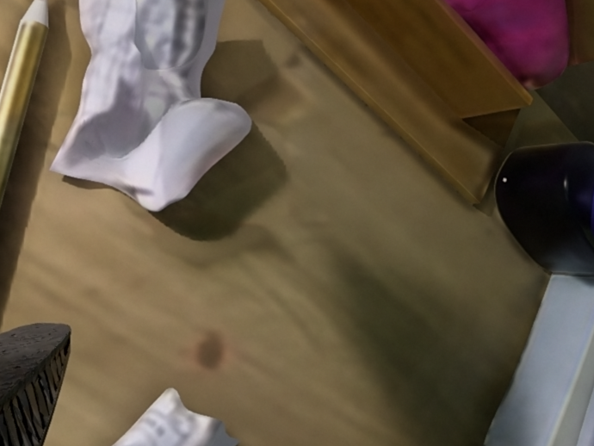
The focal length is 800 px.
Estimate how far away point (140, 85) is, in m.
0.259
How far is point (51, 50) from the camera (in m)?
0.260
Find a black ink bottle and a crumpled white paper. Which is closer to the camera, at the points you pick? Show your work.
Black ink bottle: at (526, 200), depth: about 37.1 cm
Crumpled white paper: at (140, 91), depth: about 26.0 cm
Comparison: 26.0 < 37.1
Closer to the camera: crumpled white paper
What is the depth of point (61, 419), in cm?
25.3
